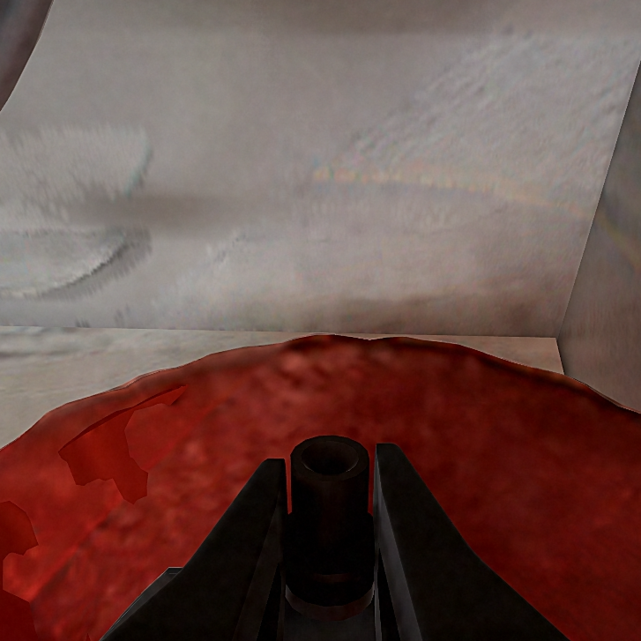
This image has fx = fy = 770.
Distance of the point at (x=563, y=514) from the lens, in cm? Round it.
The range from the camera to the point at (x=563, y=514) is 27 centimeters.
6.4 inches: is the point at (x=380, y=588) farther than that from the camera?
no
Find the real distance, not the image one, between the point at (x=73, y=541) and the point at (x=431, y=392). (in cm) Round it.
The distance of the point at (x=73, y=541) from the point at (x=431, y=392) is about 13 centimeters.
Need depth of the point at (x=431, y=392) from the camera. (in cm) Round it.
The point at (x=431, y=392) has a depth from the camera of 27 centimeters.
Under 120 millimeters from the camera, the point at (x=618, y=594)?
no
